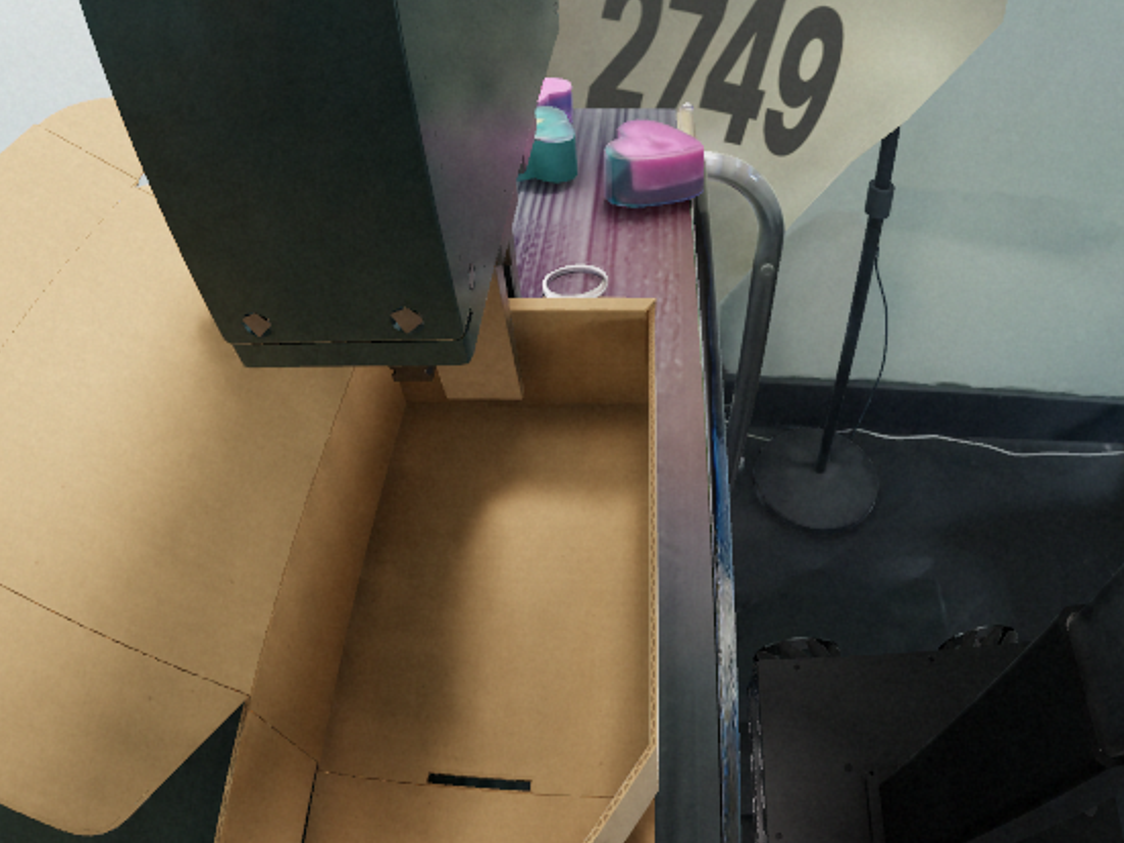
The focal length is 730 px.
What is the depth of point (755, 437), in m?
1.676
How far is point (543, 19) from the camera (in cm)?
17.5
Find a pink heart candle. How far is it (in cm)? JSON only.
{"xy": [643, 168], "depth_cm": 30.8}
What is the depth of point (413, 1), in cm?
7.4
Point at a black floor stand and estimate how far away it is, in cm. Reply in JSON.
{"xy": [845, 486], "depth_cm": 156.0}
